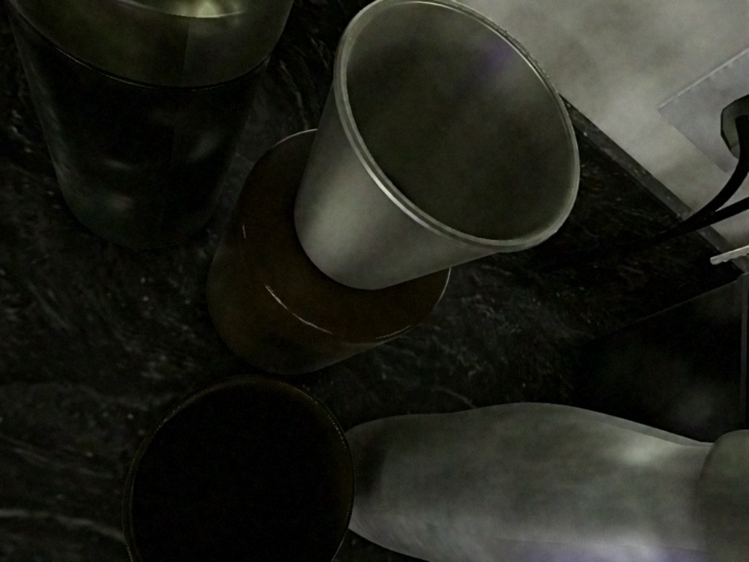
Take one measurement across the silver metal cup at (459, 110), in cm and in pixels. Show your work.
True span ≈ 9.2 cm
Edge pixels: (413, 278), (485, 16)
Apparent span = √((485 - 413)² + (278 - 16)²) = 272 px
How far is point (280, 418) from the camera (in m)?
0.28
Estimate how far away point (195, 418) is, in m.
0.27
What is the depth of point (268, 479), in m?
0.28
